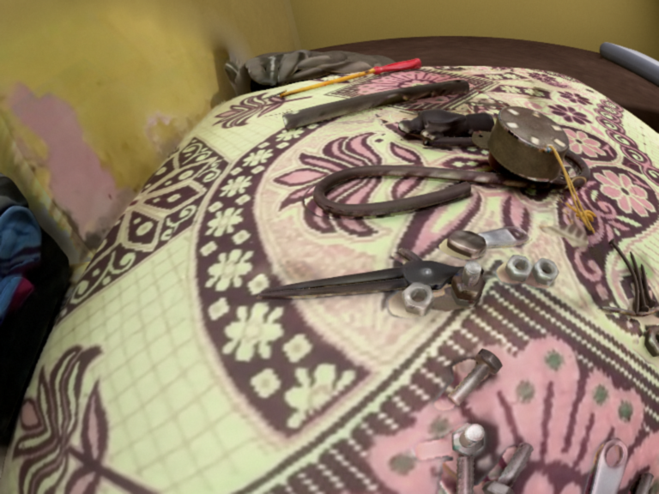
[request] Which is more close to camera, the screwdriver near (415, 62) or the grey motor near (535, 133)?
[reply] The grey motor.
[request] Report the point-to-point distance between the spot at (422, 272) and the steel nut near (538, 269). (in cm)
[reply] About 5.7 centimeters.
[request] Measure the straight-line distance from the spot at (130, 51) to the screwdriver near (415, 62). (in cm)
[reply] About 40.8 centimeters.
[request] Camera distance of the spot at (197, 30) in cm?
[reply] About 39.1 centimeters.
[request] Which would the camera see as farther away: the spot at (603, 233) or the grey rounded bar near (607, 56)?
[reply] The grey rounded bar near (607, 56).
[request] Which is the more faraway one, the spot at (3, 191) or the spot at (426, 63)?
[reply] The spot at (426, 63).
